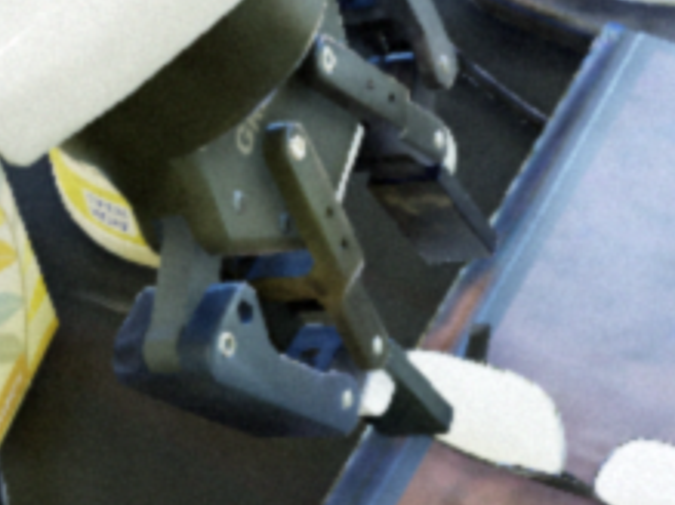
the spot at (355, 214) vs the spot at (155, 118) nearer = spot at (155, 118)
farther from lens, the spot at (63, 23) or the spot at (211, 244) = spot at (211, 244)
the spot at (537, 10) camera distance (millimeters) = 678
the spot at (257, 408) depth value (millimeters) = 377
